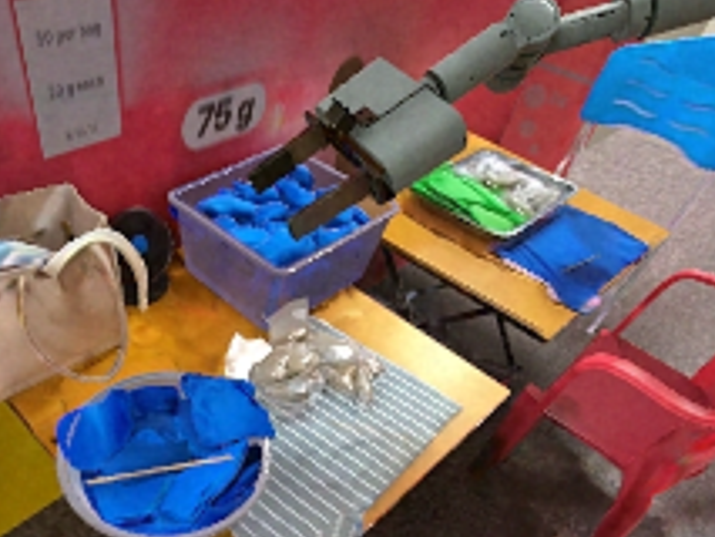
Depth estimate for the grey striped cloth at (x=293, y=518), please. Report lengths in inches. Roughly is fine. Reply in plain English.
Looks like 25 inches.
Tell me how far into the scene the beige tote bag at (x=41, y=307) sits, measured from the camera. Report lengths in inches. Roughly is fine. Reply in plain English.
About 24 inches from the camera.
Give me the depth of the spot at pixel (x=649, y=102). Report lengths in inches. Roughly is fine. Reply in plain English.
It's 70 inches away.
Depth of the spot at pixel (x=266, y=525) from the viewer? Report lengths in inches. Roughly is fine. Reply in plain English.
It's 24 inches away.
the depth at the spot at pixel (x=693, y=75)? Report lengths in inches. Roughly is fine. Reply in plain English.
It's roughly 68 inches from the lens.
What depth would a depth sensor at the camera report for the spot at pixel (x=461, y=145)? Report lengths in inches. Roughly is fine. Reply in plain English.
The camera is 24 inches from the spot at pixel (x=461, y=145).
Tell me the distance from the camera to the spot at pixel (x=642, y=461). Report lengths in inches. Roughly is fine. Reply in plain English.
Maybe 45 inches.
